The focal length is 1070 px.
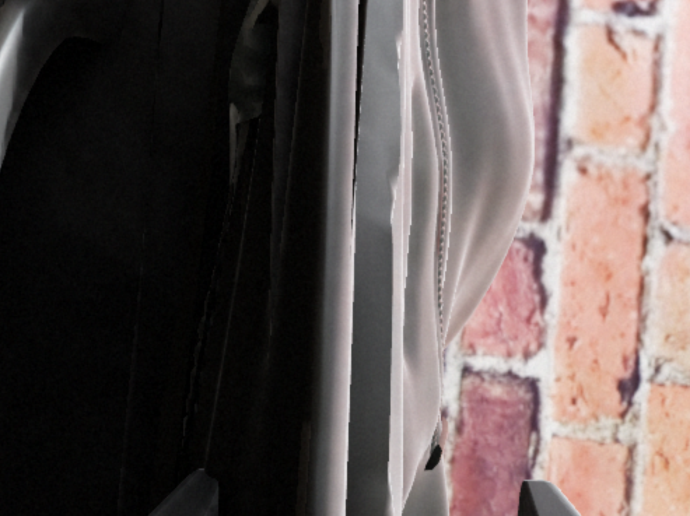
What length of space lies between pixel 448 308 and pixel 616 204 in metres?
0.433

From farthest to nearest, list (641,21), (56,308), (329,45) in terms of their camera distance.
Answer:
1. (641,21)
2. (56,308)
3. (329,45)

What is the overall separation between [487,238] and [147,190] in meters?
0.316

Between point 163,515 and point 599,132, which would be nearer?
point 163,515

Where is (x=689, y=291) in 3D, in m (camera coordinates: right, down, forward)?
(0.252, 0.025, 0.780)

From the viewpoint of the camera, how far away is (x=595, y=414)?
2.584ft

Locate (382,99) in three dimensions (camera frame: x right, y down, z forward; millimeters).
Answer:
(4, -16, 105)

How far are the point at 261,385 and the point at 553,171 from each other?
0.711 metres

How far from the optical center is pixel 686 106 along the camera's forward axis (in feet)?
2.549

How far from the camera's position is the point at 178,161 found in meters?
0.116

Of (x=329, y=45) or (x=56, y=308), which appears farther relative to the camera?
(x=56, y=308)

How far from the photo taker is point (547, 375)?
2.587 ft

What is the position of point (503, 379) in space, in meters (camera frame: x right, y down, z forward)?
(0.117, 0.090, 0.791)

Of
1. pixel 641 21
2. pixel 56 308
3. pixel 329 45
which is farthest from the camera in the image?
pixel 641 21

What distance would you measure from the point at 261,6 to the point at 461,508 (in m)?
0.741

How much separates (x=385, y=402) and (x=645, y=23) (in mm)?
727

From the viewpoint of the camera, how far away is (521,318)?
78.8cm

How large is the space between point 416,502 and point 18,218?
0.860 ft

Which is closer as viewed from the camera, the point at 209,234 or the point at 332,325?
the point at 332,325

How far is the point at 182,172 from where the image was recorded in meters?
0.117

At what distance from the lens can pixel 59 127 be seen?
109mm

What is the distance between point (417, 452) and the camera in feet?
0.962

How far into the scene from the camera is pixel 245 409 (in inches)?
3.86
